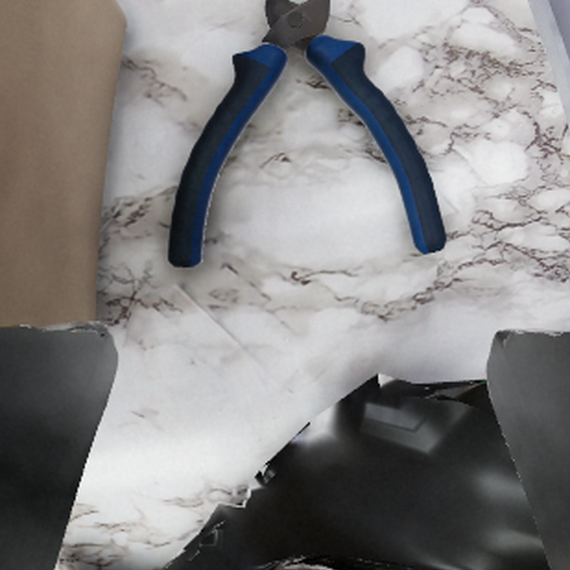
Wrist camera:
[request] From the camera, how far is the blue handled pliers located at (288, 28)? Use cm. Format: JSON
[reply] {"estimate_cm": 22.7}
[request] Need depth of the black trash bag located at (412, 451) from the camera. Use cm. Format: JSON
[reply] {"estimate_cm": 18.7}
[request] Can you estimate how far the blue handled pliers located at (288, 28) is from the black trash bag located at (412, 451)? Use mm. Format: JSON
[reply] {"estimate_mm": 195}
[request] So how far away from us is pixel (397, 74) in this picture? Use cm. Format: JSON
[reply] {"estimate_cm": 23.8}
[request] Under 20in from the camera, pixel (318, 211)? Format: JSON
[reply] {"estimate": true}
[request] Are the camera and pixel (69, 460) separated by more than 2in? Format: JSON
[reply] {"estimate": true}
